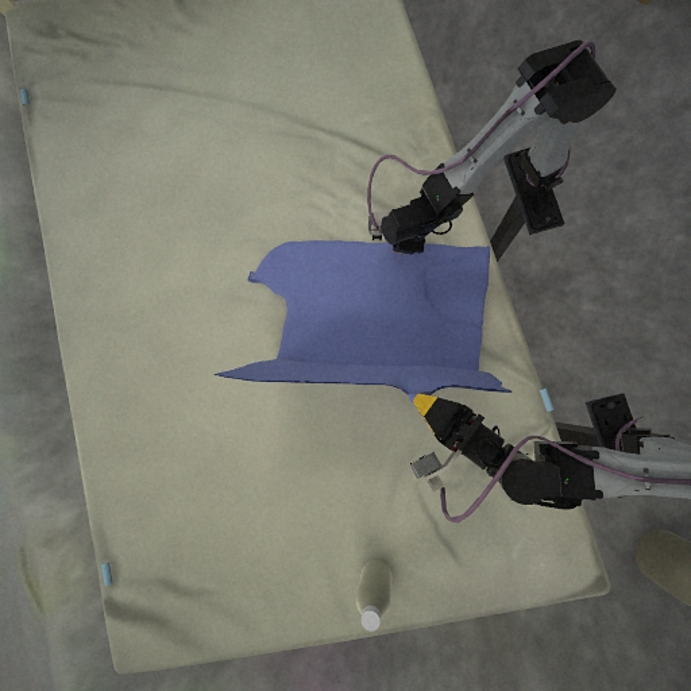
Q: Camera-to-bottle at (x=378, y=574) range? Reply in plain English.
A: Around 851 mm.
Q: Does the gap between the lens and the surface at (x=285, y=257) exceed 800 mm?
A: yes
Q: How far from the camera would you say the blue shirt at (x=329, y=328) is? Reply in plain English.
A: Roughly 1007 mm.
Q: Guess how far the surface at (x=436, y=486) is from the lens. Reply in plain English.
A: Around 637 mm.
